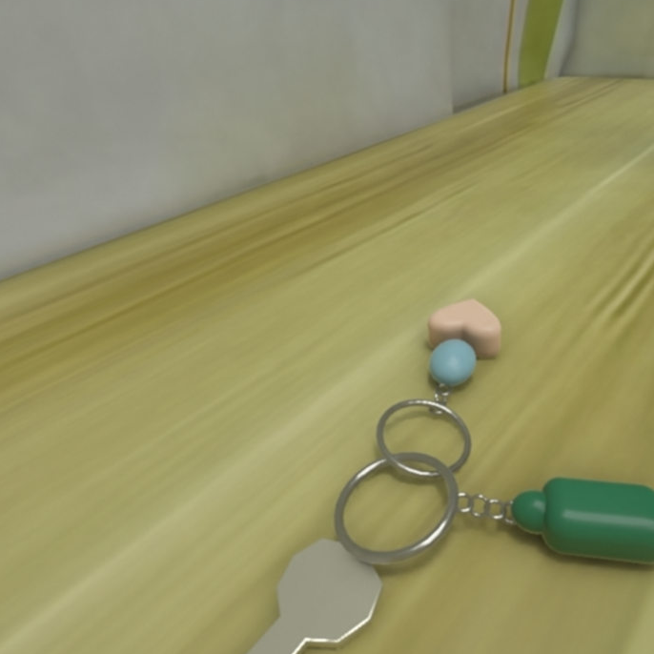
What distance separates the green keychain charm @ (610, 514) from the camera?
1. 32 millimeters 2. 150 millimeters 3. 53 millimeters 4. 89 millimeters
Answer:
4. 89 millimeters
Checking: how far is the point at (114, 242) from my camera right now?
1. 266 millimeters 2. 719 millimeters 3. 1182 millimeters 4. 437 millimeters
Answer:
1. 266 millimeters
Work out how far the point at (642, 51) is from the green keychain charm @ (610, 514).
1. 961 millimeters 2. 553 millimeters
Answer:
2. 553 millimeters
How far does the point at (640, 408) sit from the point at (584, 23)?
1. 527 millimeters 2. 276 millimeters
Answer:
1. 527 millimeters
Is it the point at (107, 484) or the point at (584, 23) that's closer to the camera?
1. the point at (584, 23) 2. the point at (107, 484)
Answer:
2. the point at (107, 484)
